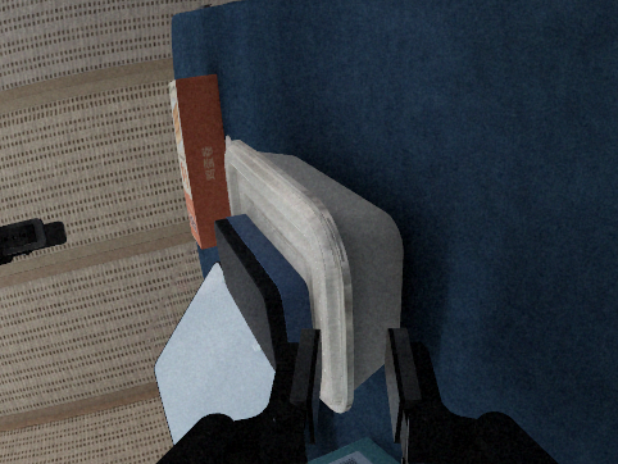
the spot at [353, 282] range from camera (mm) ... 191
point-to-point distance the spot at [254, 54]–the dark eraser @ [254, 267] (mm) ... 220
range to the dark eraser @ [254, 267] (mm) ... 230
